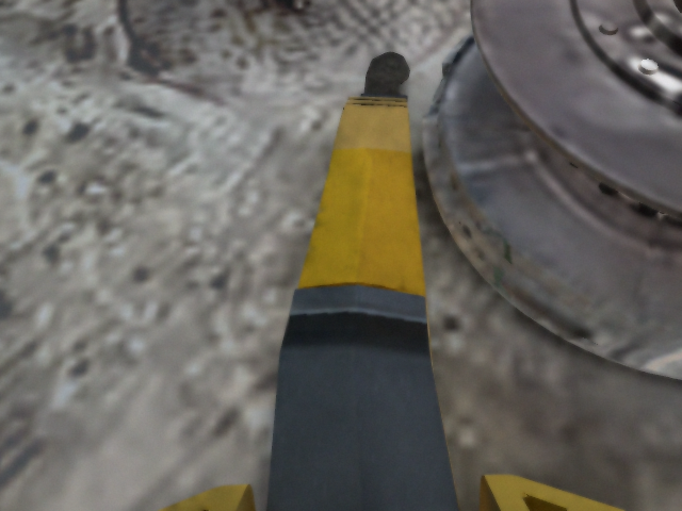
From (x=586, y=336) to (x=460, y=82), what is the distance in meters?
0.060

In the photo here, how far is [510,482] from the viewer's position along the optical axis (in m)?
0.082

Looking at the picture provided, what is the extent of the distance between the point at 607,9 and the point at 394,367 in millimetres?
70

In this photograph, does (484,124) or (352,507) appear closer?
(352,507)

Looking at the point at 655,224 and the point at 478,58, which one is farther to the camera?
the point at 478,58

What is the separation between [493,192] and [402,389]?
42mm

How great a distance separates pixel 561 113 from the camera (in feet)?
0.288

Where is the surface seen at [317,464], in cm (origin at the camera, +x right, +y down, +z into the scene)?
(-0.3, 3.1, 8.7)

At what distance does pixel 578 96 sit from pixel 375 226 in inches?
1.60

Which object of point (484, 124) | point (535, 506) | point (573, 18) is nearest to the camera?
point (535, 506)

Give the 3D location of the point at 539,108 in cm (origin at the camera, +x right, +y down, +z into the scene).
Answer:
(3.0, -2.2, 8.9)

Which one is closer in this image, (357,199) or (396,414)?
(396,414)

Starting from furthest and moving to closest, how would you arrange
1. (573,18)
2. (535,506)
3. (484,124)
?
(484,124) > (573,18) > (535,506)

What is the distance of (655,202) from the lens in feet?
0.258

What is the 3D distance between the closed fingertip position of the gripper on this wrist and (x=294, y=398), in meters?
0.019

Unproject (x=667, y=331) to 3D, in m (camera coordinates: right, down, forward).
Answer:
(0.053, 0.012, 0.094)

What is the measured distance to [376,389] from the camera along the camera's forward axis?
92mm

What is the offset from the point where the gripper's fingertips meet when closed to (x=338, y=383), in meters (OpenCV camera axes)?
(-0.004, -0.017, 0.002)

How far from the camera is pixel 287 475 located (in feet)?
0.286

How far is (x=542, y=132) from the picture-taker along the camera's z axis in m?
0.086

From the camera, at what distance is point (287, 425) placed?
9.1 centimetres

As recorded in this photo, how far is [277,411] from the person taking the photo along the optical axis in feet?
0.304

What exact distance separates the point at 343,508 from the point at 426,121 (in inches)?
3.16

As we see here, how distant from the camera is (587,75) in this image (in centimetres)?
9.1

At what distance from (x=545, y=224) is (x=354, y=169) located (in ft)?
0.127
